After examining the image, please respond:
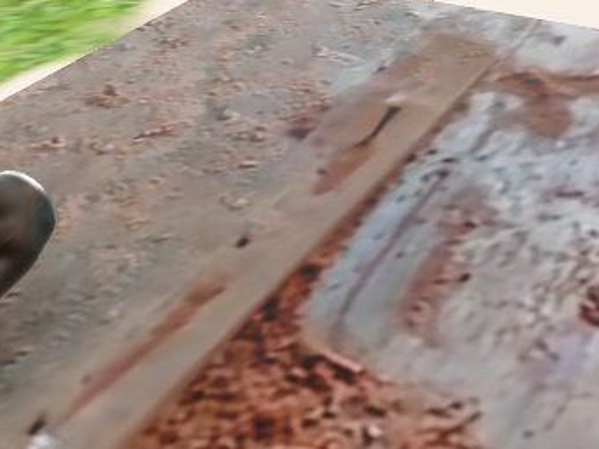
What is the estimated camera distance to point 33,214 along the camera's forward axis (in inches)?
13.85

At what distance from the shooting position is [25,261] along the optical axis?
349 mm

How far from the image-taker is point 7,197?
348 mm

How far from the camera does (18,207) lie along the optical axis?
13.69 inches

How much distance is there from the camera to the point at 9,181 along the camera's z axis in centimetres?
35.5
